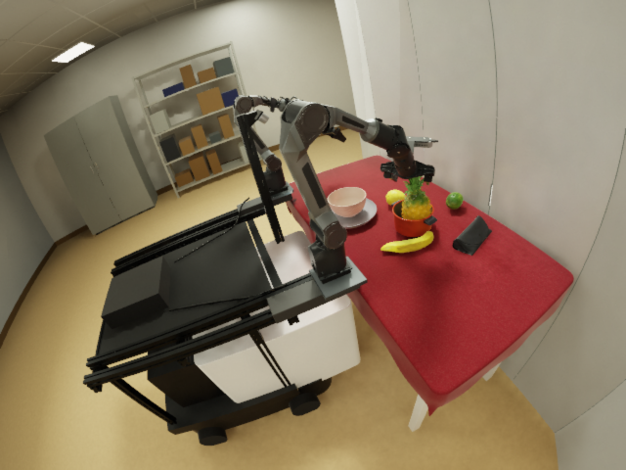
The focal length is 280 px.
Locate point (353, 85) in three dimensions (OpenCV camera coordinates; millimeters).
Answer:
(266, -979, 1663)

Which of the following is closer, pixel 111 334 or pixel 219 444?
pixel 111 334

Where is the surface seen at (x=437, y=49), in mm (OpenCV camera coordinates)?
(464, -690, 821)

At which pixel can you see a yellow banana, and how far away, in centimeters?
(420, 244), 83.1 centimeters

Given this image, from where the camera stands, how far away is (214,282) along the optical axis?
0.915m

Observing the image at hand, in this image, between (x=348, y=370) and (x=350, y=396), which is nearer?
(x=350, y=396)

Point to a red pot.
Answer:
(425,224)

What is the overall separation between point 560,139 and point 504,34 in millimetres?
346

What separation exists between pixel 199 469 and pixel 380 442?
87.5 centimetres

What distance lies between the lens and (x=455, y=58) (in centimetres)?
77.0

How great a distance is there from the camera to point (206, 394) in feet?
3.390

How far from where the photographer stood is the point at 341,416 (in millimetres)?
1120

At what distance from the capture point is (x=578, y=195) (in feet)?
1.762

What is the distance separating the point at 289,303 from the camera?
0.732 m

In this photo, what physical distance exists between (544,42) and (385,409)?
149.7 cm

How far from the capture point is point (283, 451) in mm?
1015

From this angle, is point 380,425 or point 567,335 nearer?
point 567,335

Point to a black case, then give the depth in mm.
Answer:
(481, 230), 819 mm

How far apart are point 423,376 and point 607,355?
711 mm

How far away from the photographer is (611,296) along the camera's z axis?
47.1cm

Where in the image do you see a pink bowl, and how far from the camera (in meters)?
(353,196), 1.103 meters
